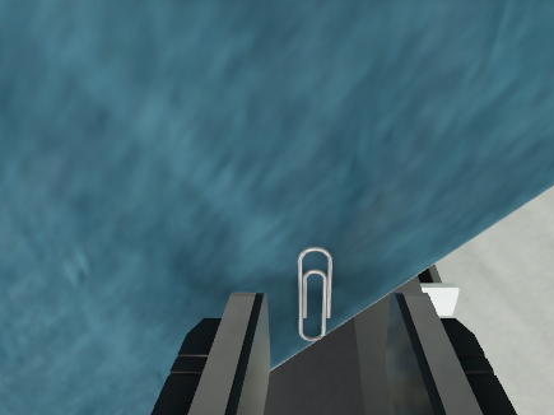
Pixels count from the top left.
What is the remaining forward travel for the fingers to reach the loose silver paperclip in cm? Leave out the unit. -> 1.5
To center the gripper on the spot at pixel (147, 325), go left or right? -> left
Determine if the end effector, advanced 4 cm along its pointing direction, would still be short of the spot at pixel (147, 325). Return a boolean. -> False
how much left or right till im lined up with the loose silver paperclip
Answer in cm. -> left 0.6
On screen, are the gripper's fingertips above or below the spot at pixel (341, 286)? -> Below
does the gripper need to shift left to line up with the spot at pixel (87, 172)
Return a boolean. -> True
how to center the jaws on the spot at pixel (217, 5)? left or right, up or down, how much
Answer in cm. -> left 1.8 / up 6.2
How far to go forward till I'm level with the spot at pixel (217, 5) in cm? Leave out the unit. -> 0.8
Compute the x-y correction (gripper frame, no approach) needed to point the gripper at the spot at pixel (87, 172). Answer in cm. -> left 4.7 / up 3.3
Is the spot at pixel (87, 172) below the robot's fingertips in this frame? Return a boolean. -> False
